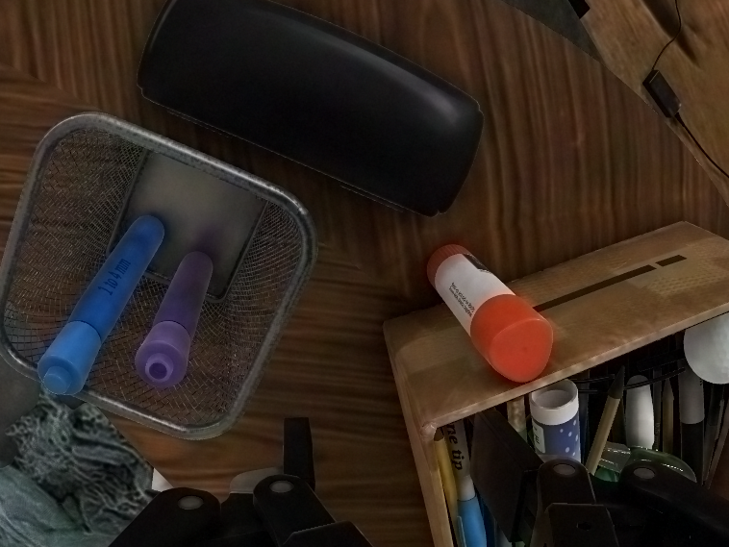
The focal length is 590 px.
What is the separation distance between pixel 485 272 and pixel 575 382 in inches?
2.80

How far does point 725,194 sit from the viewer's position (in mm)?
1394

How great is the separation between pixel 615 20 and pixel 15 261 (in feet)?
4.576

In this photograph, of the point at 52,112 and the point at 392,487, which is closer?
the point at 52,112

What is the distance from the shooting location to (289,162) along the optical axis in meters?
0.286

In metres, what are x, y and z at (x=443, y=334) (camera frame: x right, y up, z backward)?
(0.039, -0.029, -0.284)

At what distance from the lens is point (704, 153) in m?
1.344

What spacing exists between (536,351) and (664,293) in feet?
0.277

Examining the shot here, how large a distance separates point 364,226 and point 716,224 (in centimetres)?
22.9

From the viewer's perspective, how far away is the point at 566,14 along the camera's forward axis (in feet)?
2.534

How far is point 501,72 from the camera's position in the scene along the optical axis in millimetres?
286

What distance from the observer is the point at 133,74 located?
0.856ft

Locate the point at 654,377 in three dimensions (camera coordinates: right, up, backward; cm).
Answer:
(15.7, -5.4, -28.9)

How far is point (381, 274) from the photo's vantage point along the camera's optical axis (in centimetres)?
31.0

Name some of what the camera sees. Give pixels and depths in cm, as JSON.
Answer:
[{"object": "black case", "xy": [314, 77], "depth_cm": 24.2}, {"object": "mesh bin", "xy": [218, 201], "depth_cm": 28.4}, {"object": "purple marker", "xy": [184, 299], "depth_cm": 22.6}]

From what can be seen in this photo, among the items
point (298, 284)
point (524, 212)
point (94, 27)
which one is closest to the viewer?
point (298, 284)

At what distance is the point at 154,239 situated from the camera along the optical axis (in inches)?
10.43

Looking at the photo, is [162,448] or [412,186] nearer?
[412,186]
